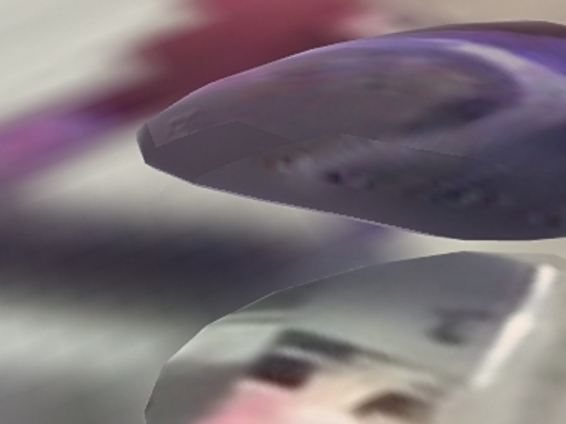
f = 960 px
Where along the depth axis is the spot at (406, 373), counting from the camera?
A) 12 centimeters
B) 7 centimeters
C) 20 centimeters
D) 33 centimeters
C) 20 centimeters

If you stretched a string from the spot at (212, 161) straight to the spot at (281, 309), how long would it be?
A) 3 centimeters
B) 10 centimeters
C) 6 centimeters
D) 4 centimeters
D) 4 centimeters

Could you estimate how far the spot at (353, 154) is from the camera?
A) 49 centimeters
B) 106 centimeters
C) 22 centimeters
C) 22 centimeters

How far away does the spot at (212, 161) sit from the point where this was shot?
A) 65 centimeters
B) 24 centimeters
C) 39 centimeters
B) 24 centimeters

The spot at (463, 191) — depth?
A) 22 centimeters
B) 37 centimeters
C) 62 centimeters
A) 22 centimeters

Along the viewing direction, how far away is the spot at (308, 311)?
A) 38 centimeters
B) 22 centimeters
B) 22 centimeters

how far between the spot at (308, 311) and the spot at (308, 112)
A) 5 centimeters
B) 3 centimeters
A) 5 centimeters

